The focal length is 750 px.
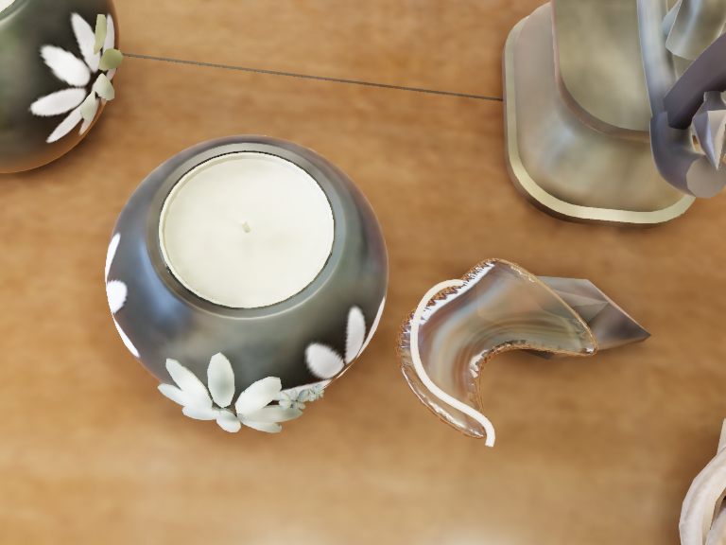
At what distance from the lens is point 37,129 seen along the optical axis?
7.40 inches

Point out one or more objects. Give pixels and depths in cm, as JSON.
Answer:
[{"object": "curved translucent ornament", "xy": [510, 304], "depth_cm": 18.6}, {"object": "tea light", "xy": [267, 242], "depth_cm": 15.6}, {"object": "dark round ornament", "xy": [183, 332], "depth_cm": 14.9}]

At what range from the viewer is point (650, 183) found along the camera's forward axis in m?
0.218

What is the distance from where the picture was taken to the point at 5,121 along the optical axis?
7.14 inches

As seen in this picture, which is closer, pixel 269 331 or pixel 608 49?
pixel 269 331

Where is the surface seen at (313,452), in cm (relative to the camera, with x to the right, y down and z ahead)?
(-1.3, 4.6, 19.3)

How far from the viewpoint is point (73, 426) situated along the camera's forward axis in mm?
189

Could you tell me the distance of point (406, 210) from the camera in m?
0.225

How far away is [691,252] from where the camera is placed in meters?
0.229

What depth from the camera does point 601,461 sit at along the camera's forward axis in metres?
0.199

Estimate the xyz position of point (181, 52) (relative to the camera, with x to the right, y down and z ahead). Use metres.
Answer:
(-0.058, -0.071, 0.241)

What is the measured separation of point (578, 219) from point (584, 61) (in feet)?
0.156

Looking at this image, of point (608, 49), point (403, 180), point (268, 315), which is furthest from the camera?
point (403, 180)

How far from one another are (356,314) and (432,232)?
0.232 feet

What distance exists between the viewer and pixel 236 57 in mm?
243

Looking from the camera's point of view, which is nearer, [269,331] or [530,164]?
[269,331]

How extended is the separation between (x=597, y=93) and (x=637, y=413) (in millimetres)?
88

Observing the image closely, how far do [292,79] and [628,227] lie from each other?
11.5cm
